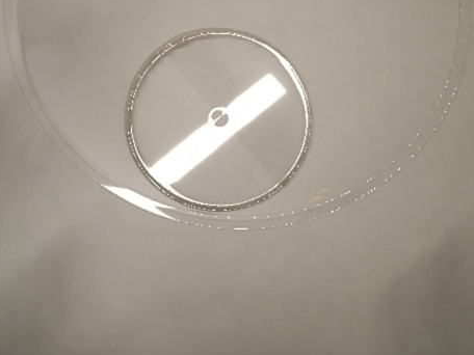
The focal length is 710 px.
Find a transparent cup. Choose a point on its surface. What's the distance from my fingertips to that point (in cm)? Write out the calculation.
Where the fingertips would meet: at (231, 217), depth ≈ 12.9 cm
Transparent cup: at (253, 71), depth ≈ 20.5 cm
Ahead = object depth - fingertip depth = 20.5 - 12.9 = 7.6 cm
Right of the fingertips ≈ 0.9 cm
Down from the fingertips ≈ -3.1 cm
Straight-line distance = √(ahead² + right² + down²) = √(7.6² + 0.9² + (-3.1)²) = 8.3 cm
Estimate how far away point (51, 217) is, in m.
0.197
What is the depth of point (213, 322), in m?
0.192
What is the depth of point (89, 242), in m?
0.196
